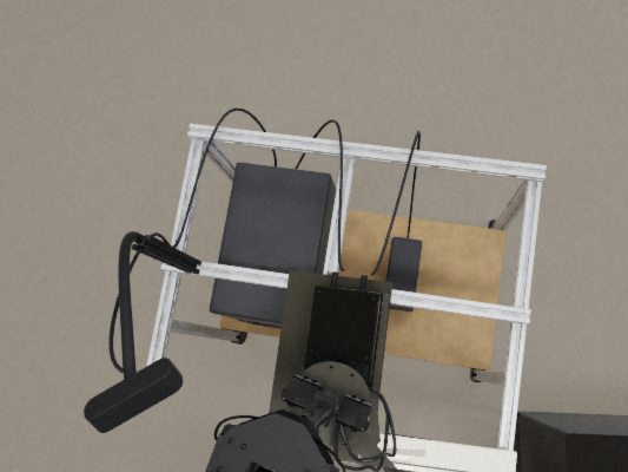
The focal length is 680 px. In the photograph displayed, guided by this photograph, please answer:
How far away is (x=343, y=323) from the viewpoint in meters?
0.905

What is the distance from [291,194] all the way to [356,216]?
0.314 meters

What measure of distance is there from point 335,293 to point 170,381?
0.341m

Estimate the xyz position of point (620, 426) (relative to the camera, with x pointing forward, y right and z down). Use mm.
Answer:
(1114, 506, 314)

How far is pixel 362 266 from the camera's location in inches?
53.83

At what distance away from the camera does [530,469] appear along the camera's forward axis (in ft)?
4.052

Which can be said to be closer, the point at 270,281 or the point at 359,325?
the point at 359,325

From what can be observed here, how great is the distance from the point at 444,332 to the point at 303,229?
41.0 cm

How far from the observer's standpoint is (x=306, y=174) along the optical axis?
1.103 metres

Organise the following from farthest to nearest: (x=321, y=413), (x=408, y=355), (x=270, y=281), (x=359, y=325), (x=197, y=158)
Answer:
(x=408, y=355), (x=197, y=158), (x=270, y=281), (x=359, y=325), (x=321, y=413)

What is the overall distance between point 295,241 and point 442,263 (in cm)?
39.0

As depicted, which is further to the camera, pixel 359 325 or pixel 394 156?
pixel 394 156

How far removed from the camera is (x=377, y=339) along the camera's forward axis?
0.934 m

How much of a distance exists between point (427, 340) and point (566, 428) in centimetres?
34.4

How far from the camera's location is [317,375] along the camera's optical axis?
862 mm

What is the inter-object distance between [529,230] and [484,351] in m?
0.391

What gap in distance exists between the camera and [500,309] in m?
0.949

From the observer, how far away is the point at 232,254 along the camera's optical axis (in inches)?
43.08

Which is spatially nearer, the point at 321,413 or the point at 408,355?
the point at 321,413

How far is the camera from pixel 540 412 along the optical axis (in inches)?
55.82

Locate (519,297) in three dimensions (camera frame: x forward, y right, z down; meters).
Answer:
(0.968, 0.293, 0.089)

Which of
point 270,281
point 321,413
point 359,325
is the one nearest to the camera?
point 321,413

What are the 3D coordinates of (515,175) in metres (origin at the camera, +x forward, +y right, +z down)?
(0.983, 0.292, -0.088)
